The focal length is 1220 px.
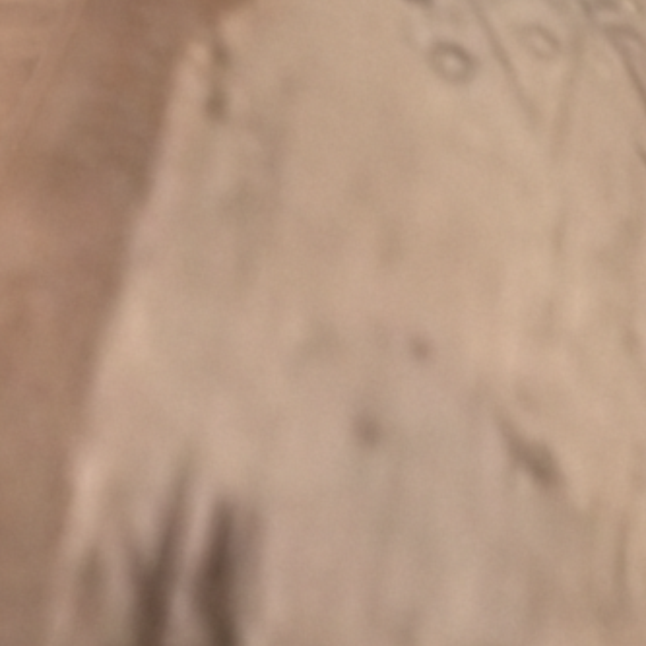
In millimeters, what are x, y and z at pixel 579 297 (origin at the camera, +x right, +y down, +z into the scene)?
(33, -3, 159)

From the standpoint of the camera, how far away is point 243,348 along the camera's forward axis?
0.128 meters

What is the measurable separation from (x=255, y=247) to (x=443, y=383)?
1.05 inches

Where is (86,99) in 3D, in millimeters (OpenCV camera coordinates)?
(-25, -24, 130)

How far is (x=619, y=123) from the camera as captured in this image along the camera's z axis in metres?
0.180

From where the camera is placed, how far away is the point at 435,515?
13.1 cm

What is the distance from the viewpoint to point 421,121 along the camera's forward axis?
6.23 inches

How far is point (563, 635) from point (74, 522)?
0.183 ft

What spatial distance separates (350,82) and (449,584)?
6.4cm

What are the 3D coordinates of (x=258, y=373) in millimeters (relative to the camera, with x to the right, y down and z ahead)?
(-7, 5, 127)

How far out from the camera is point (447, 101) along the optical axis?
162 millimetres

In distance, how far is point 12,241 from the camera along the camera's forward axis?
4.63 inches

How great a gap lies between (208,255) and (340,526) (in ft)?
0.105

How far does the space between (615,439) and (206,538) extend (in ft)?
0.192

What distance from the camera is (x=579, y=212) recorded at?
0.547 feet

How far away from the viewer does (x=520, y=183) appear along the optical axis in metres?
0.163

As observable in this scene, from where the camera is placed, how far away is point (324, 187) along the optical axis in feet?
0.474

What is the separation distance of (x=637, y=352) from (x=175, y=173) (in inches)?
2.58
